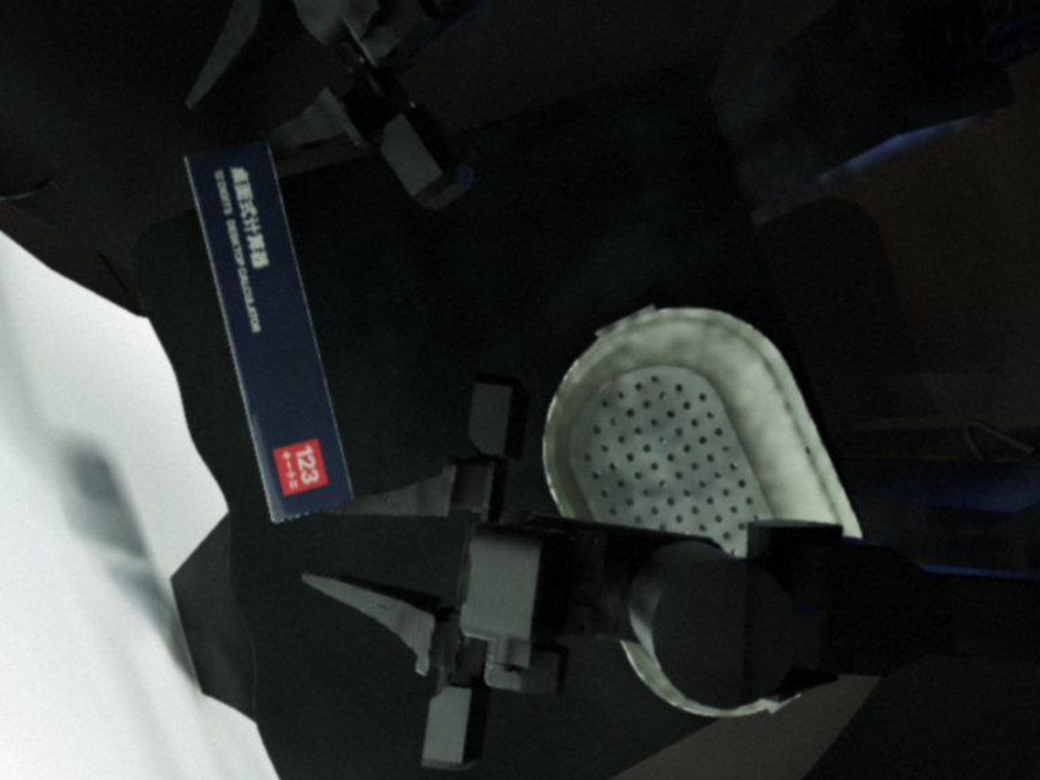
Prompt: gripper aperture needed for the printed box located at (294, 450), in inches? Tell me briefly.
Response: Approximately 1.5 inches.

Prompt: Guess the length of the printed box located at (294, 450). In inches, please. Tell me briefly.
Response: Around 7.0 inches, longest side.

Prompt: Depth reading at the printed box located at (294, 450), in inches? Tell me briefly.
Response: 14.9 inches.

